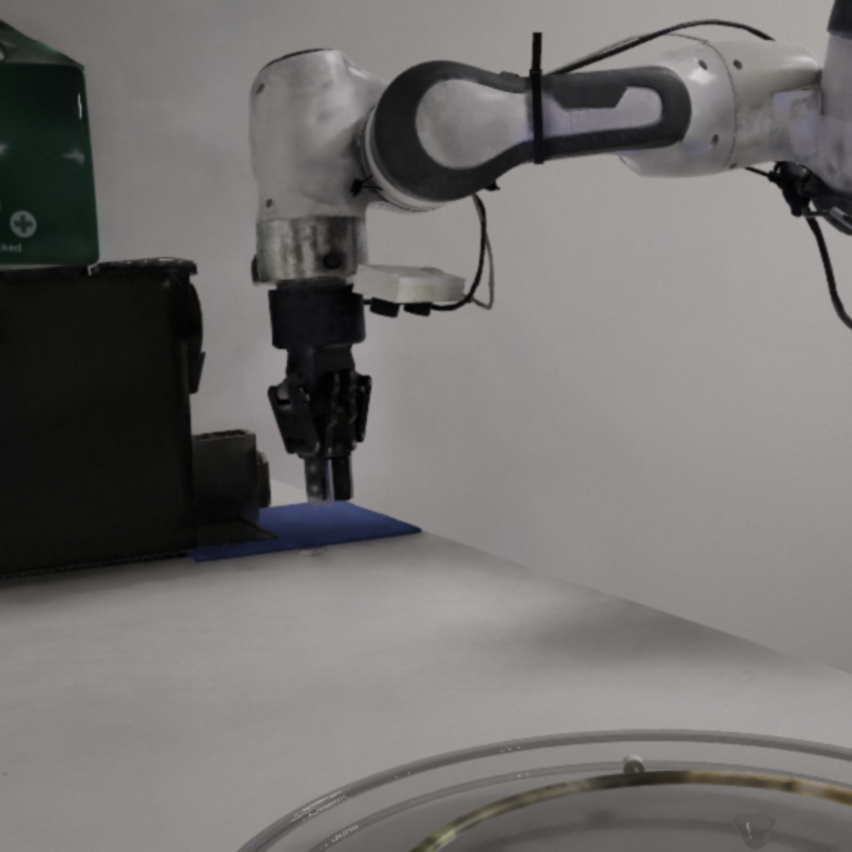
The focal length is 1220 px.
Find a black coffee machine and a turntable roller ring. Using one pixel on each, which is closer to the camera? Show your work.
Black coffee machine: pixel (67, 478), depth: about 99.2 cm
Turntable roller ring: pixel (809, 787), depth: about 41.1 cm
Compare the depths: 41.1 < 99.2
Answer: turntable roller ring
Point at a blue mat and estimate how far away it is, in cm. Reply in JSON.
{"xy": [336, 530], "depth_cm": 109.3}
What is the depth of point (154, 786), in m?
0.499
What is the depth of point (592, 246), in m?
2.018
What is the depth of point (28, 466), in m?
0.978
